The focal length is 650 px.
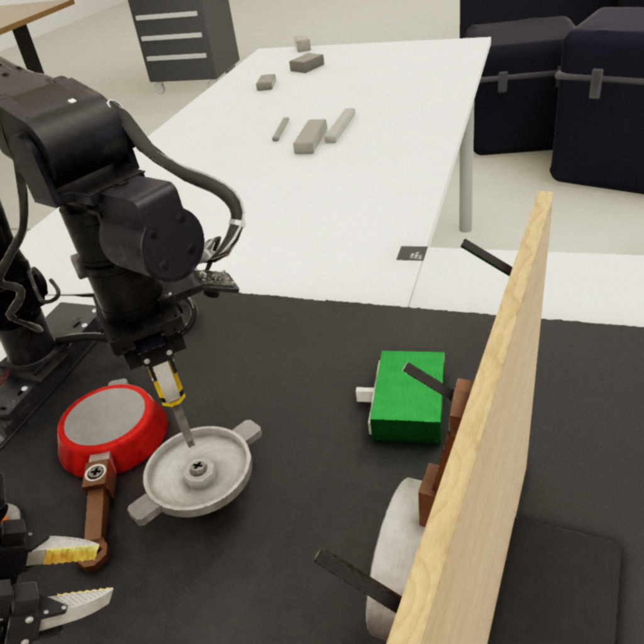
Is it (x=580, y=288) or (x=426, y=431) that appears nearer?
(x=426, y=431)

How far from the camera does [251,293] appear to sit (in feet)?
3.585

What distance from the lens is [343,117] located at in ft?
5.499

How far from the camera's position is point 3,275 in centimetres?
73.8

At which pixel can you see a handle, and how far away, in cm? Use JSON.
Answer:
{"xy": [100, 488], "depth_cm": 72.3}

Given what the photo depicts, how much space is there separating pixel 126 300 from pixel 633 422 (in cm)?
57.2

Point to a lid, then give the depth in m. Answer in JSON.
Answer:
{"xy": [177, 497], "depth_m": 0.680}

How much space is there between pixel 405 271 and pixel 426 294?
79mm

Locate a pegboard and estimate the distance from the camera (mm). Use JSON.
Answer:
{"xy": [554, 573], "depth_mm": 595}

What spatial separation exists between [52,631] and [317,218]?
0.934 m

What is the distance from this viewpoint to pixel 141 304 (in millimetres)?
562

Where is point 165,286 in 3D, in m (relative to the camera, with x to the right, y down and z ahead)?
(-0.142, -0.032, 0.590)

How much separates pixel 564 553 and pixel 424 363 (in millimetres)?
280

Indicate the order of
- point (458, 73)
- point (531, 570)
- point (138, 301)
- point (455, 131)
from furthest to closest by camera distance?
point (458, 73) > point (455, 131) > point (531, 570) > point (138, 301)

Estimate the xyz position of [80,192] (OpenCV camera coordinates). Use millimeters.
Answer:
(-183, -98, 489)

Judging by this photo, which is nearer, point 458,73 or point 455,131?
point 455,131

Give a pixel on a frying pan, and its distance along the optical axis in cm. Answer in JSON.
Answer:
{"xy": [126, 413], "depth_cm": 80.4}

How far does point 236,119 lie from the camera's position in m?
1.823

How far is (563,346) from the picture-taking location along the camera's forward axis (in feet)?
2.825

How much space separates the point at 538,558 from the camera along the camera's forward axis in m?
0.609

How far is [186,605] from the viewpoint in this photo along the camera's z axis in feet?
2.052
